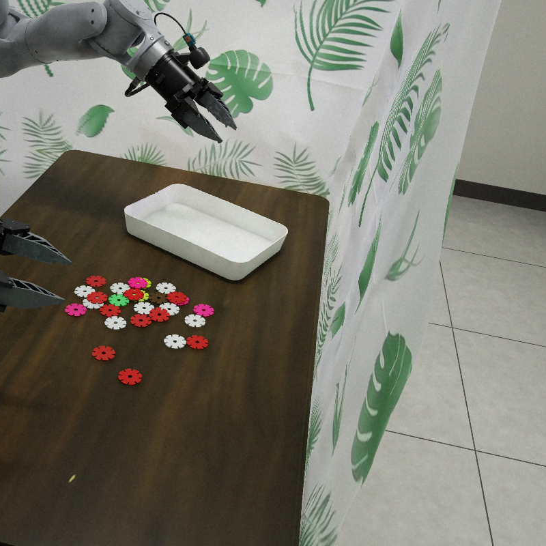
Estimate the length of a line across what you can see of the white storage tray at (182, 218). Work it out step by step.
Actual size ~ 27.4 cm
Edge pixels: (137, 201), (269, 257)
Apparent size = sqrt((269 - 137)**2 + (257 - 201)**2) = 143 px
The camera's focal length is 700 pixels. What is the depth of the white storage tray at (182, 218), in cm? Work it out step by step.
Depth = focal length * actual size / apparent size = 700 * 27.4 / 143 = 134.1 cm
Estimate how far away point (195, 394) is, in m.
0.94
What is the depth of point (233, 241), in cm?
129.4
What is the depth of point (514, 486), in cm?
185.9
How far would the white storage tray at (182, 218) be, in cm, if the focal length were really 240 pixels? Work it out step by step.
Depth = focal length * actual size / apparent size = 240 * 27.4 / 143 = 46.0 cm
